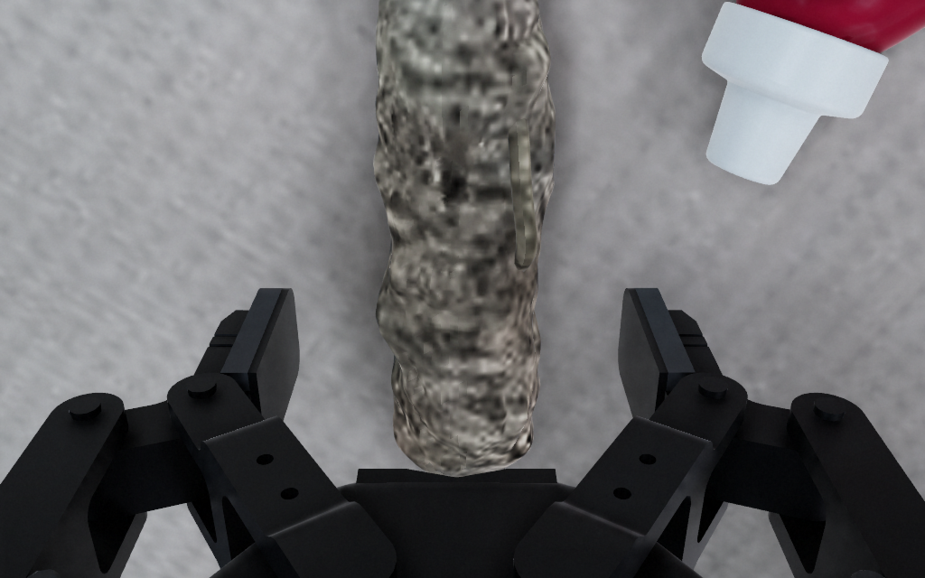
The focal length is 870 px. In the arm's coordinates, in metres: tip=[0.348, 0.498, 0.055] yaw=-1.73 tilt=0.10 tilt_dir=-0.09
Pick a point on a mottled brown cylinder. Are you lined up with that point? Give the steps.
Mottled brown cylinder: pixel (496, 61)
Spot straight below the gripper: (458, 308)
Error right in the image ≈ 0.007 m
Error up in the image ≈ 0.057 m
Image right, in the arm's axes = (cos(yaw), sin(yaw)) = (cos(-1.73), sin(-1.73)) = (-0.159, -0.987)
Image up, in the arm's axes = (-sin(yaw), cos(yaw)) = (0.987, -0.159)
Move = error right × image right + error up × image up = 0.007 × (-0.159, -0.987) + 0.057 × (0.987, -0.159) = (0.055, -0.016) m
Target = tip + move = (0.348, 0.498) + (0.055, -0.016) = (0.403, 0.482) m
Length of the move = √(0.055² + (-0.016)²) = 0.057 m
Lined up (within 0.02 m)? 0.057 ≥ 0.02, so no
